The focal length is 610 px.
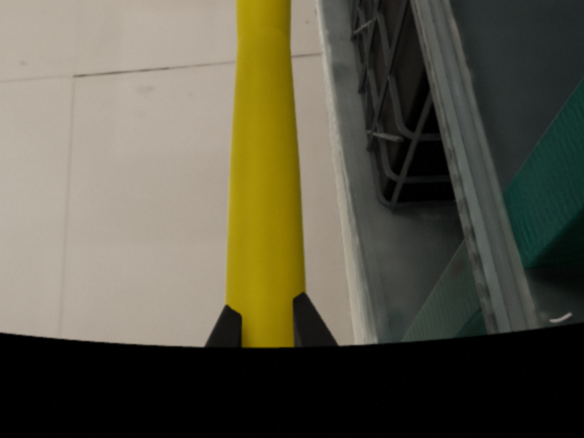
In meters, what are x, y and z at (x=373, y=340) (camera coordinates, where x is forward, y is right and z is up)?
(0.798, 0.105, -0.157)

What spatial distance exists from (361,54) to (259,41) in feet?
2.750

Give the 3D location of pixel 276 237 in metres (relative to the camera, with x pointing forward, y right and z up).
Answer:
(0.137, -0.003, -0.004)

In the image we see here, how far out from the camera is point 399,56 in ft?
2.355

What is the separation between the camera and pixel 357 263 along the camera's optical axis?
829 millimetres

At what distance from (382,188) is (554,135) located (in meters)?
0.553

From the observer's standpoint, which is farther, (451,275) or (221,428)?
(451,275)

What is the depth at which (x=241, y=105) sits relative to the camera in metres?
0.156

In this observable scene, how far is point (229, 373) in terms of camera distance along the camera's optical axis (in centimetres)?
2.0

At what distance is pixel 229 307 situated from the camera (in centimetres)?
13.3

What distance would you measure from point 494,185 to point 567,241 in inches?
2.54

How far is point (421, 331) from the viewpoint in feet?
1.728

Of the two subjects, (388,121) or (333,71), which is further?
(333,71)

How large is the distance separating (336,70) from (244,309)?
86.3 cm

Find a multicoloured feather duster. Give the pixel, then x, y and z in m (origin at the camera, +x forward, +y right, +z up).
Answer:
(266,0), at (0.170, -0.007, 0.061)

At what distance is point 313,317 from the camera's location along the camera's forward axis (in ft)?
0.405

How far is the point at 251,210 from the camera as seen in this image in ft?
0.459

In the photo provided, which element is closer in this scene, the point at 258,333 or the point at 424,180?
the point at 258,333
